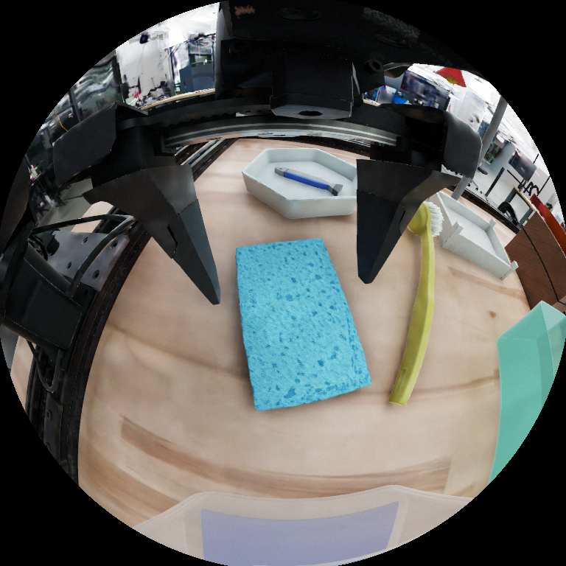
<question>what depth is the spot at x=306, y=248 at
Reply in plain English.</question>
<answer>13.4 cm or so.</answer>
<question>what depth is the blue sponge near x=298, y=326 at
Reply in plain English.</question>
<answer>10.5 cm or so.</answer>
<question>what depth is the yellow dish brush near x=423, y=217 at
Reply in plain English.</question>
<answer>14.8 cm or so.</answer>
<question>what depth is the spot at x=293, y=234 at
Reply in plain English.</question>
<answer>16.0 cm or so.</answer>
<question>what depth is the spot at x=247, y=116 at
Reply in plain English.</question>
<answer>5.3 cm or so.</answer>
